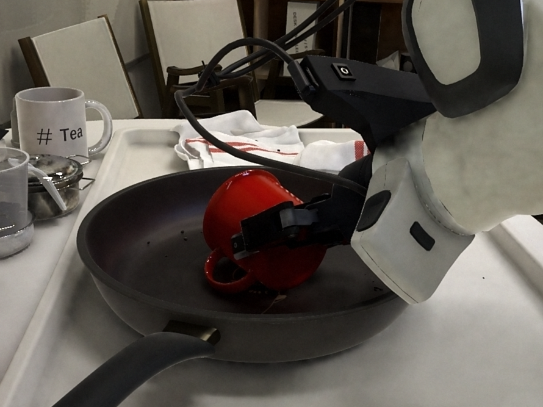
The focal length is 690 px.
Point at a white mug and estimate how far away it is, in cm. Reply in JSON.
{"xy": [62, 126], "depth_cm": 85.6}
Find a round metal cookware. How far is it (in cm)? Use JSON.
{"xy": [78, 172], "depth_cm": 76.6}
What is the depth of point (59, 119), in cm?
85.1
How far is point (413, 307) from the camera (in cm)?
60.7
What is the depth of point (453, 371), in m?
0.522
